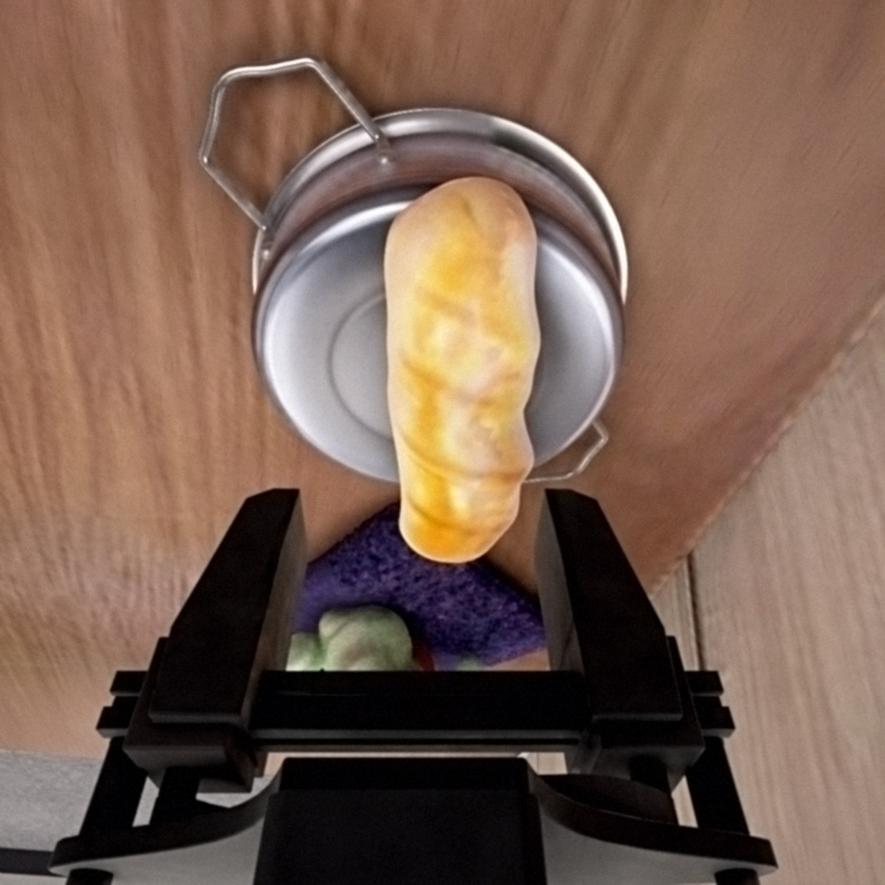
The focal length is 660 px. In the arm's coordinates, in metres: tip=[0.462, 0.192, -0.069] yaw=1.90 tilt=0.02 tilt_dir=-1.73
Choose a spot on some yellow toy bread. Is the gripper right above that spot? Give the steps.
Yellow toy bread: at (449, 311)
Where the gripper would land: (424, 484)
Offset right in the image ≈ 0.005 m
Offset up in the image ≈ 0.045 m
Image right, in the arm's axes = (cos(yaw), sin(yaw)) = (cos(1.90), sin(1.90)) = (-0.323, 0.946)
Image up, in the arm's axes = (-sin(yaw), cos(yaw)) = (-0.946, -0.323)
Move = offset right * image right + offset up * image up = 0.005 * (-0.323, 0.946) + 0.045 * (-0.946, -0.323) = (-0.044, -0.010) m
New position = tip + move = (0.462, 0.192) + (-0.044, -0.010) = (0.418, 0.182) m
Distance to move = sqrt((-0.044)^2 + (-0.010)^2) = 0.045 m
Lined up (within 0.02 m)? 0.045 >= 0.02, so no
